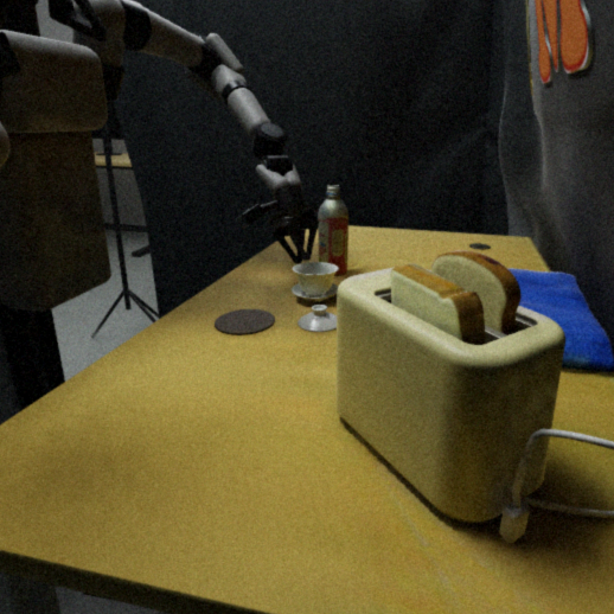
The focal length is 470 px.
- Which has more distance from the camera: the white teacup at column 315, row 286 or the cream toaster at column 442, row 437? Reply in plain English.
- The white teacup, I'd say.
- Say the depth of the dark brown round coaster at column 230, row 320. I need it in mm. Reply in plain English.
- The camera is 814 mm from the dark brown round coaster at column 230, row 320.
- I'd like the distance from the camera to the toaster cable at column 510, row 516. I need it in mm. Reply in plain English.
- Approximately 382 mm.
- Less than 2000 mm between the lens and the bottle at column 338, row 232?
- Yes
- camera to the surface at column 129, row 538 longer than camera to the surface at column 579, row 298?
- No
- Could you figure out which of the surface at column 228, row 20 and the surface at column 365, row 552 is farther away? Reply in plain English.
- the surface at column 228, row 20
- Please determine how far apart the surface at column 365, row 552 and the bottle at column 338, row 232 are. I need it in mm. Reply in plain English.
- I'd say 686 mm.
